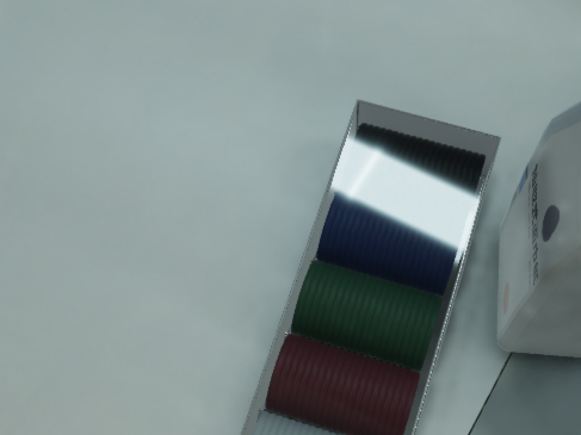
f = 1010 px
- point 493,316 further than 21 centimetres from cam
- yes
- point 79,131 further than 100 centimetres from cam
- no
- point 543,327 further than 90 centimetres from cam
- no
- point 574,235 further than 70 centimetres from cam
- no
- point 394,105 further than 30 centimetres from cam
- yes
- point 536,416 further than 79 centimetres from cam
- no
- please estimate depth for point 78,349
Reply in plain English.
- 52.0 centimetres from the camera.
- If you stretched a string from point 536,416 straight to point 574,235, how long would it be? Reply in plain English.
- About 14.8 centimetres, straight-line.
